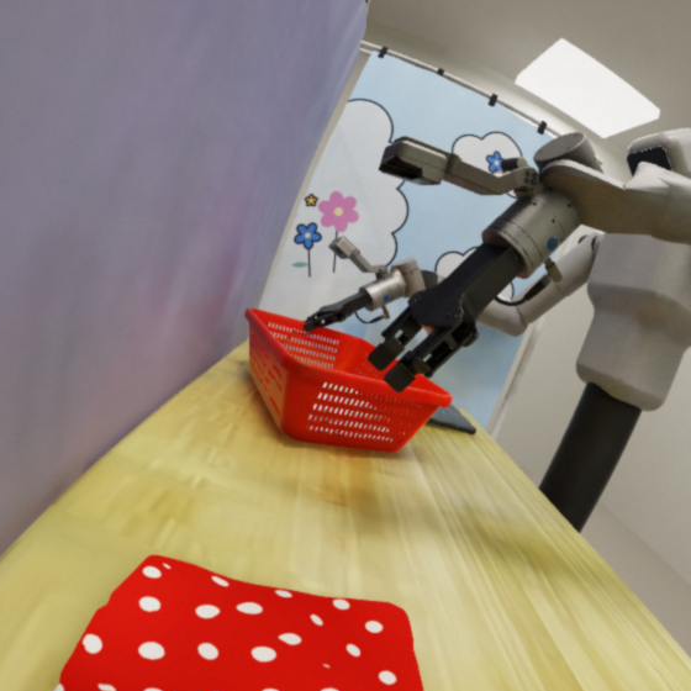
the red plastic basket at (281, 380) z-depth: 508 mm
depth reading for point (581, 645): 242 mm
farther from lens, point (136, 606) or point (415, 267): point (415, 267)
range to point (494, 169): 971 mm
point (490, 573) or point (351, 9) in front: point (490, 573)
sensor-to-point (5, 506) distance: 184 mm
